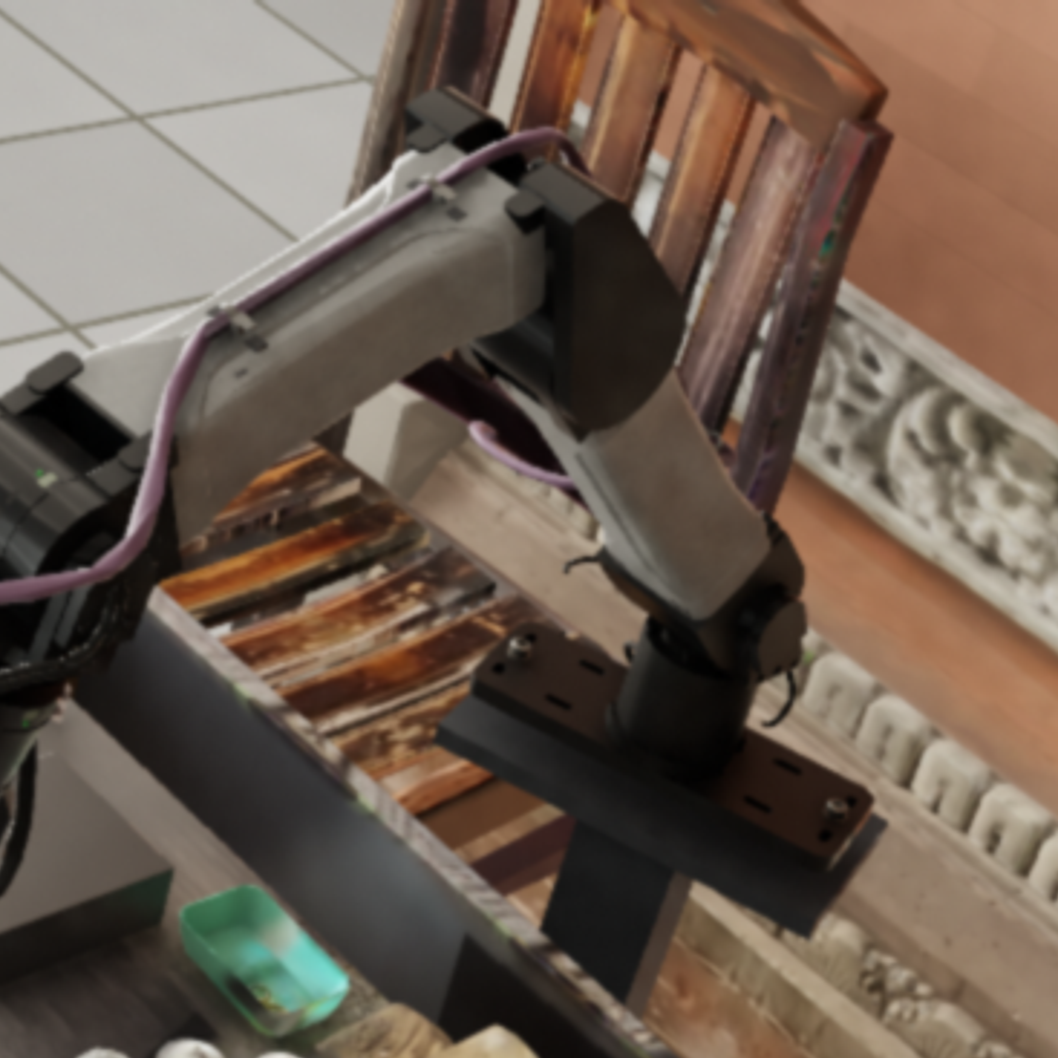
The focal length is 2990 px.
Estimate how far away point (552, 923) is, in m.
1.53
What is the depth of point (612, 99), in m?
2.18
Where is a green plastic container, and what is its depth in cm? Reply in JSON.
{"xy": [278, 955], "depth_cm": 132.1}
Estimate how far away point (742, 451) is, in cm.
214.7
